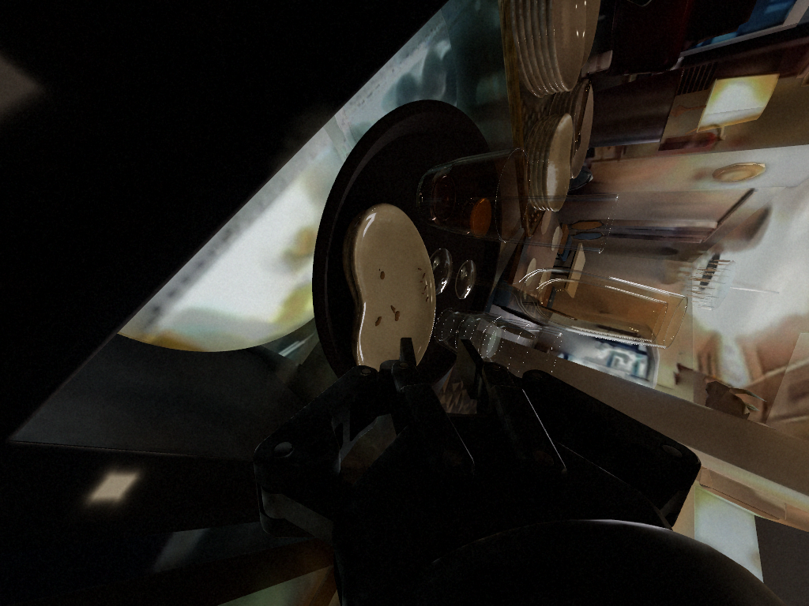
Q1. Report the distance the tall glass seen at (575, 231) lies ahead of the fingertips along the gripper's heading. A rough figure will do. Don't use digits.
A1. eleven centimetres

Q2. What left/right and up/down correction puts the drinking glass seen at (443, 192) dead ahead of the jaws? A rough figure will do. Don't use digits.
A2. two centimetres right and twelve centimetres up

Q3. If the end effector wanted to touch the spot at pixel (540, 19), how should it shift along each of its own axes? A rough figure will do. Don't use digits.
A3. fourteen centimetres right, thirty-one centimetres up and nineteen centimetres forward

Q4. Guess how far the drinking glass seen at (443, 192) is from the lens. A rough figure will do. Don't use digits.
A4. twenty-four centimetres

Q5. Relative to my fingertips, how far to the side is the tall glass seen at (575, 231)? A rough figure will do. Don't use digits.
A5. seventeen centimetres right

